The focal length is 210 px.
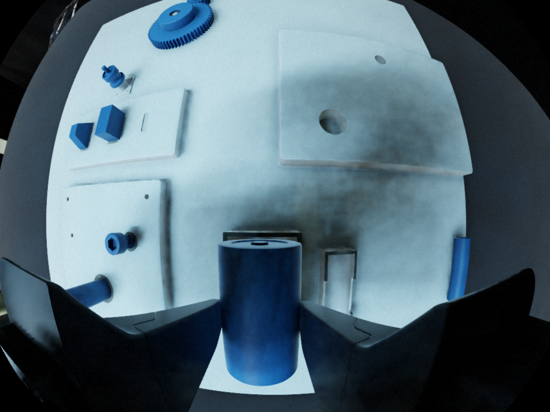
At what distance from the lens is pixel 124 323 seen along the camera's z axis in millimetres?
35

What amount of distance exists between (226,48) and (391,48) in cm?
13.1

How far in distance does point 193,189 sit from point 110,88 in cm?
13.7

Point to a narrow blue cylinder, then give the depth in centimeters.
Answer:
(459,252), 11.1 centimeters

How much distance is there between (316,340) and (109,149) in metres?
0.167

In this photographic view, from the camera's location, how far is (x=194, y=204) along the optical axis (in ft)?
0.406

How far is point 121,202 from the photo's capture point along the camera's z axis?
0.377 feet

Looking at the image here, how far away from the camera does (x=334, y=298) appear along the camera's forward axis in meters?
0.120

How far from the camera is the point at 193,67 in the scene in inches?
5.12

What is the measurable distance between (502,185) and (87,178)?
39.6 centimetres

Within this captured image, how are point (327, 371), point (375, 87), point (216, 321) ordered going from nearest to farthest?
point (327, 371) → point (216, 321) → point (375, 87)

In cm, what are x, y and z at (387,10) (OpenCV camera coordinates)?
(12.2, -21.2, 13.7)

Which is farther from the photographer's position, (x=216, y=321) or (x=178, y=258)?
(x=178, y=258)

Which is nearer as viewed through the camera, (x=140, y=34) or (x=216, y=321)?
(x=216, y=321)

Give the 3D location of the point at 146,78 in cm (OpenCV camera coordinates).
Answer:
(-10.5, -10.5, 13.0)

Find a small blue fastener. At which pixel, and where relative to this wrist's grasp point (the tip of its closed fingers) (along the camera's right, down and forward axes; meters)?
(119,244), offset (-0.079, -0.024, 0.013)

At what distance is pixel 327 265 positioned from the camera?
10.8cm

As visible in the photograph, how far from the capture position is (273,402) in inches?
4.75

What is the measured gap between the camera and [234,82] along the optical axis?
0.129 meters
